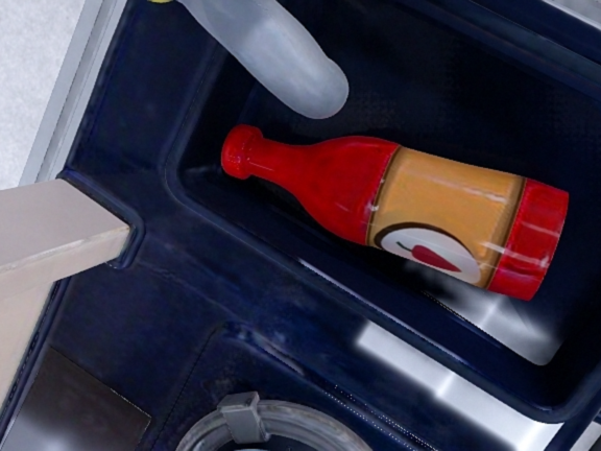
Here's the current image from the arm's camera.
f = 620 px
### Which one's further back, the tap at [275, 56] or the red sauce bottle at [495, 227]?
red sauce bottle

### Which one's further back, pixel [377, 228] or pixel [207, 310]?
pixel [207, 310]

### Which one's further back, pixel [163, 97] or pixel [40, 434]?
pixel [40, 434]

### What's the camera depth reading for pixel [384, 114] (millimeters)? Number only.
198

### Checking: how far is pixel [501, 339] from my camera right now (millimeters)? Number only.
199

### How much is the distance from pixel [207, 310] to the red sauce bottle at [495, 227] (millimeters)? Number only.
94

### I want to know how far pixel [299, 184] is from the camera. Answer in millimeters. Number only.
184

